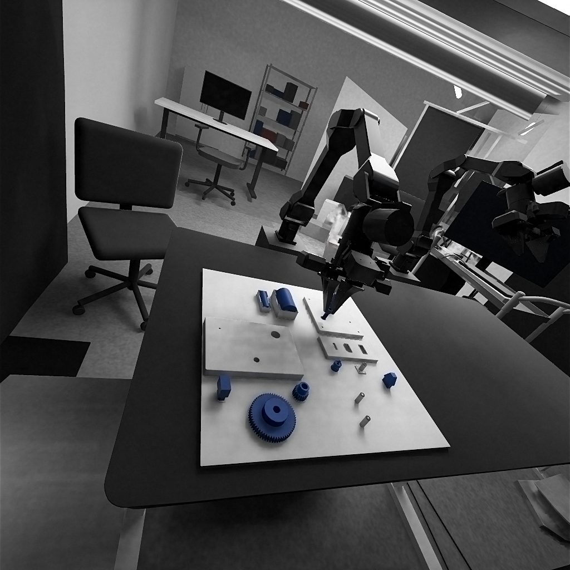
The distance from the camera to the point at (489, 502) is 1.4 m.
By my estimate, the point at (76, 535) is 0.4 m from the camera.
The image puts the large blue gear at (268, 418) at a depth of 0.3 m.
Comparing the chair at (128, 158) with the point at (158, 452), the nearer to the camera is the point at (158, 452).
